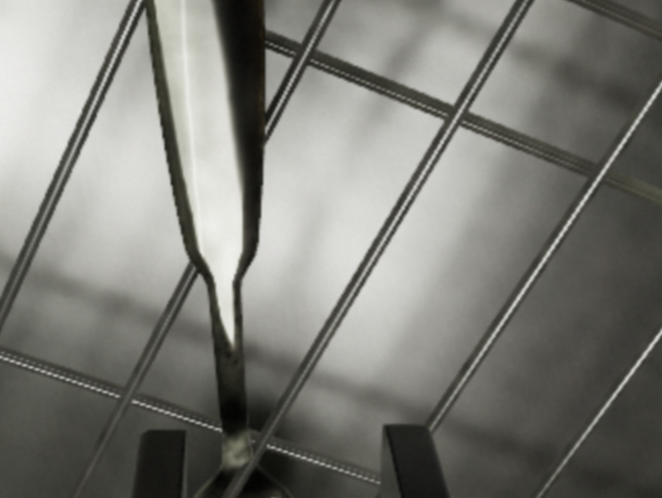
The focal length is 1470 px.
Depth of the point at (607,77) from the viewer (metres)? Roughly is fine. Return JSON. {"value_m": 0.26}
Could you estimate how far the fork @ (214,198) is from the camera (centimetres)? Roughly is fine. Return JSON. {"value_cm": 23}
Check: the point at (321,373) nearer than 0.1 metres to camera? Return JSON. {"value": false}
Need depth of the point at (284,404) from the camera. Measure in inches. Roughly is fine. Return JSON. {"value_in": 11}
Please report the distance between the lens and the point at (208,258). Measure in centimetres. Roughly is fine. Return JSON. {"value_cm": 24}
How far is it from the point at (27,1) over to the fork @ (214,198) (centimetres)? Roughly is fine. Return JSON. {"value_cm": 5}
